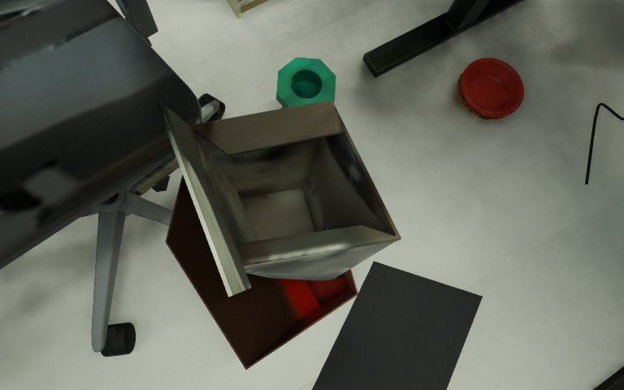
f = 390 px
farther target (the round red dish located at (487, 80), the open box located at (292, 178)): the round red dish
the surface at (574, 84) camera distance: 112.6 centimetres
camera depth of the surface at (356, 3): 113.7 centimetres
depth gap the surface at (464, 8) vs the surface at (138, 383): 14.0 centimetres
